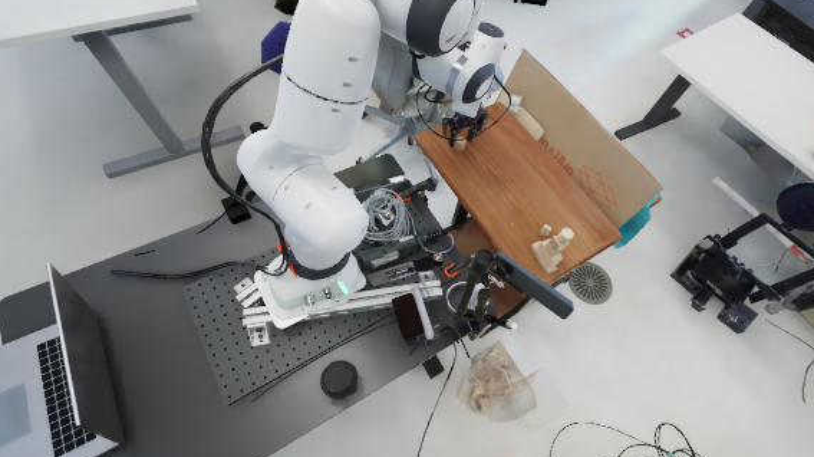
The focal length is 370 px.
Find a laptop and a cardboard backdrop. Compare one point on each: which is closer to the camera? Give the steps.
Laptop: pixel (45, 439), depth ~ 71.4 cm
Cardboard backdrop: pixel (609, 164), depth ~ 104.8 cm
Compare the depths: 71.4 < 104.8
Closer: laptop
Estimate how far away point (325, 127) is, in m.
0.472
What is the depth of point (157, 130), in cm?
172.3
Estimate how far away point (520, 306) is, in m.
1.572
